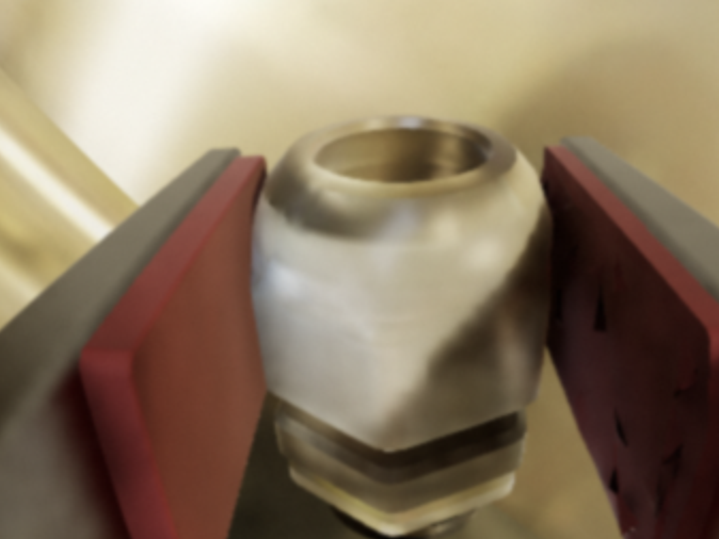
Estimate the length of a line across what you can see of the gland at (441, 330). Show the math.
Physical size ≈ 2.7 cm
Edges: (256, 325), (545, 334)
Size in the image = √((545 − 256)² + (334 − 325)²) = 289 px
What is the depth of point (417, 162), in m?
0.08
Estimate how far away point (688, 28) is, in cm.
8.3
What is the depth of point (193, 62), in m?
0.10
